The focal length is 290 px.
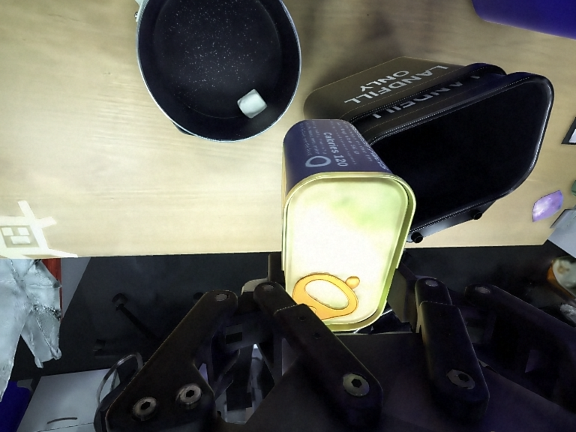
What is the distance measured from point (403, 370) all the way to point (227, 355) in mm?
65

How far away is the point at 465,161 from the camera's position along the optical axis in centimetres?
35.9

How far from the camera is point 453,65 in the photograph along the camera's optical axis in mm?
310

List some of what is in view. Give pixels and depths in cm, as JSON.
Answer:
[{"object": "purple slab", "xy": [551, 206], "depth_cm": 67.6}, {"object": "white marshmallow", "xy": [252, 108], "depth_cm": 38.1}, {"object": "black landfill bin", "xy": [372, 96], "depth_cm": 30.9}, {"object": "rounded rectangular can", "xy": [349, 255], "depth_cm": 14.1}]

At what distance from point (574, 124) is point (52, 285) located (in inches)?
43.57

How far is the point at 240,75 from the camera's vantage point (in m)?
0.378

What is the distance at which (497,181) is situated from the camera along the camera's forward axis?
321 mm

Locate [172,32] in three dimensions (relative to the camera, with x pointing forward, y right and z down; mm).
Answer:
(336, -133, -210)

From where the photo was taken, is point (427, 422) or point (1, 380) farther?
point (1, 380)

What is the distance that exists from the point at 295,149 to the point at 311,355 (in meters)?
0.101

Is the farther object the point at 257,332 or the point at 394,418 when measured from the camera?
the point at 257,332

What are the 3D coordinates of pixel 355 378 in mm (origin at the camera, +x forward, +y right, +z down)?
(69, 16, 38)

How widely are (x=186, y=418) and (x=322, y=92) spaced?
0.375 m

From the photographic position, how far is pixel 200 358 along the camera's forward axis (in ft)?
0.291

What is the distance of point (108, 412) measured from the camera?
6.7 cm

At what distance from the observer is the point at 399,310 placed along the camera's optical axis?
0.456 feet

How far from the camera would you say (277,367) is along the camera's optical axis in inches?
4.02

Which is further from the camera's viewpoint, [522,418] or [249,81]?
[249,81]
